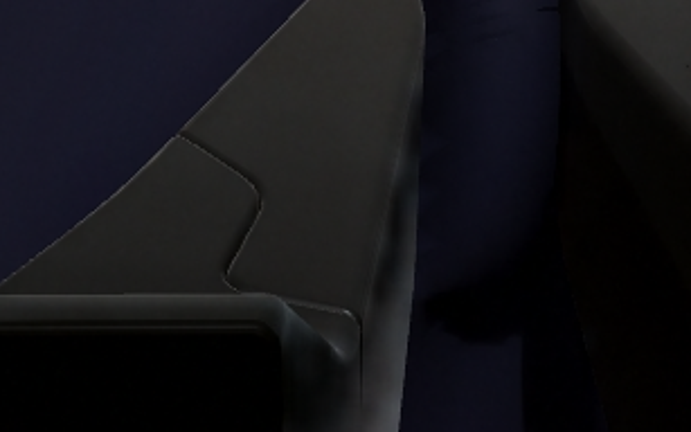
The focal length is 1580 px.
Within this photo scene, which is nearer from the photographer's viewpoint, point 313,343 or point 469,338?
point 313,343

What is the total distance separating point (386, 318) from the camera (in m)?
0.074

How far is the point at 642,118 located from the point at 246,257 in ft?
0.097

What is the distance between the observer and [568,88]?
0.328 feet

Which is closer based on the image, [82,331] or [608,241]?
[82,331]

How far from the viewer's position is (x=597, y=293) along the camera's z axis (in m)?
0.095

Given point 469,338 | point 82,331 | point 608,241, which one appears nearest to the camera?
point 82,331

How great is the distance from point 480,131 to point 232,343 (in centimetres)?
7.0

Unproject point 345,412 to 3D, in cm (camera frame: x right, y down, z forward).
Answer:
(0.0, 0.7, 5.5)

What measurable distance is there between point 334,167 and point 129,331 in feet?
0.122

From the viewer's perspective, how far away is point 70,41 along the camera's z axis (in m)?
0.114

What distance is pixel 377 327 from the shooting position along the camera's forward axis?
0.068 metres

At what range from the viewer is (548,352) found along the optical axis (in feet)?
0.423

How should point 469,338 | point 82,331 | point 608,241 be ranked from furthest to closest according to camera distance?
point 469,338
point 608,241
point 82,331

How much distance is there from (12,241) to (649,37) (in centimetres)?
4.9

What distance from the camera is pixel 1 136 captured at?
113mm

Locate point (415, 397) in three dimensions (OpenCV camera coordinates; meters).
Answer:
(0.005, 0.013, 0.117)

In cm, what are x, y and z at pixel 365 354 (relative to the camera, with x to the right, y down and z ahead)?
(0.1, 0.5, 6.3)

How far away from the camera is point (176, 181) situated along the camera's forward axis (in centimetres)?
7.0

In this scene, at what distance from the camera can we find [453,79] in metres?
0.105

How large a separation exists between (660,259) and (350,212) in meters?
0.023
